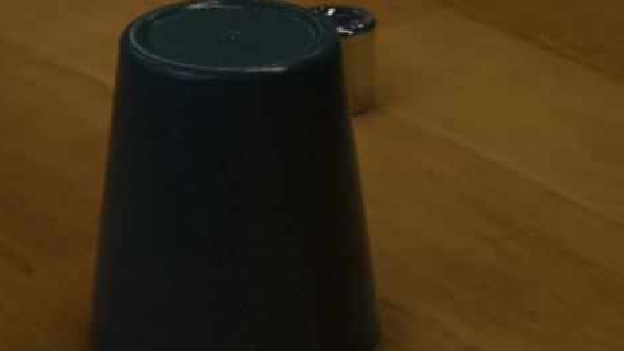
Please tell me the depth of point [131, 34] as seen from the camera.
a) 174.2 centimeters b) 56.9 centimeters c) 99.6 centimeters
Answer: b)
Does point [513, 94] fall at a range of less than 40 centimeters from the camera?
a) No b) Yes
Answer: a)
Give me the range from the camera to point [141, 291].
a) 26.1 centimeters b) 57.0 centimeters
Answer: b)
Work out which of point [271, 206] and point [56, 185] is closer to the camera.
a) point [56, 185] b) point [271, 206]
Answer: b)
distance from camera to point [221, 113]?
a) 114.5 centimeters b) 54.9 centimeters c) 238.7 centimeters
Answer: b)
